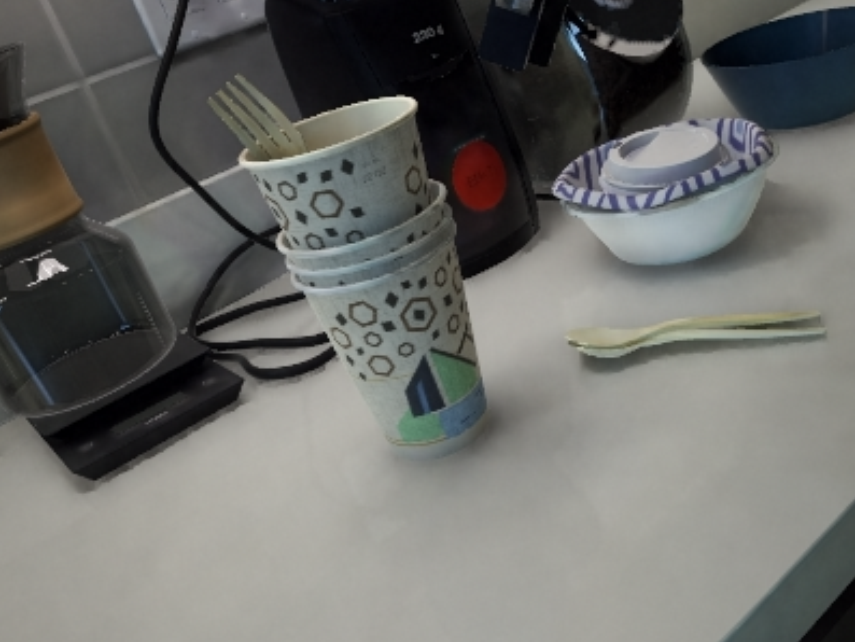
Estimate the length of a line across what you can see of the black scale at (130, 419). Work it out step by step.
True size ~ 11.8 cm
Edge pixels: (56, 453), (213, 361)
Size in the image = sqrt((213 - 56)**2 + (453 - 361)**2) = 182 px
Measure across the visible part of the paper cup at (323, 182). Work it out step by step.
True size ~ 7.6 cm
Edge pixels: (267, 201), (421, 150)
Size in the image = sqrt((421 - 267)**2 + (201 - 150)**2) = 162 px
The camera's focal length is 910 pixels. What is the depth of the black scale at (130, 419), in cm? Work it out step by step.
Distance from the camera = focal length * true size / size in the image = 910 * 11.8 / 182 = 59.0 cm
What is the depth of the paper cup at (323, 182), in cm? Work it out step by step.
Distance from the camera = focal length * true size / size in the image = 910 * 7.6 / 162 = 42.7 cm
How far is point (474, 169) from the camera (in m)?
0.668
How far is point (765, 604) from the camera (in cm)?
35.0
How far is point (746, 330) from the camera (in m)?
0.512
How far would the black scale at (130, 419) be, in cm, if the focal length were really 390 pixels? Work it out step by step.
Distance from the camera = focal length * true size / size in the image = 390 * 11.8 / 182 = 25.3 cm
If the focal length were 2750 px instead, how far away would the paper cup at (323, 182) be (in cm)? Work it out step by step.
Distance from the camera = focal length * true size / size in the image = 2750 * 7.6 / 162 = 129.0 cm
